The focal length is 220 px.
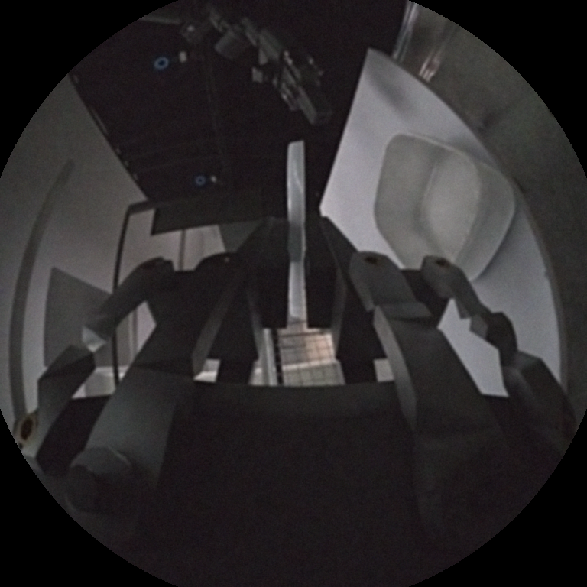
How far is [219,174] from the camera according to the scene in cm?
120.8

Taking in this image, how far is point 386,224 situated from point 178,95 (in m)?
1.170

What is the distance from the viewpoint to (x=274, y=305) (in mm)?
64

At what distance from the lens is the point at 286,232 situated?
0.264 feet

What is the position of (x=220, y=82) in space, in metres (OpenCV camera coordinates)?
(-0.338, -0.980, 0.624)

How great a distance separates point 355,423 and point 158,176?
1629 mm

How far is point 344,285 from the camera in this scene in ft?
0.157

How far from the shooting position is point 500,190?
0.268ft

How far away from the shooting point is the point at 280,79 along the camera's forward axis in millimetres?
216

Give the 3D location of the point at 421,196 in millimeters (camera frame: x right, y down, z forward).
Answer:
(146, -110, 201)

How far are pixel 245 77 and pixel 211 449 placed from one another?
1.202 metres

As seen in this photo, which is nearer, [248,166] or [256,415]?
[256,415]

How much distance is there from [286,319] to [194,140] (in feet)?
4.348

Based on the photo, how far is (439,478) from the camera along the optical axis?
0.036ft

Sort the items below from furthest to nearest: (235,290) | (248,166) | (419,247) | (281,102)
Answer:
(248,166) → (281,102) → (419,247) → (235,290)

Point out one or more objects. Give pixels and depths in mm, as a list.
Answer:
- white plastic food container (414, 212): 216 mm
- white snap-on lid (299, 179): 86 mm

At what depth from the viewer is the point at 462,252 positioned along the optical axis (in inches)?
4.22

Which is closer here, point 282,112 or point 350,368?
point 350,368
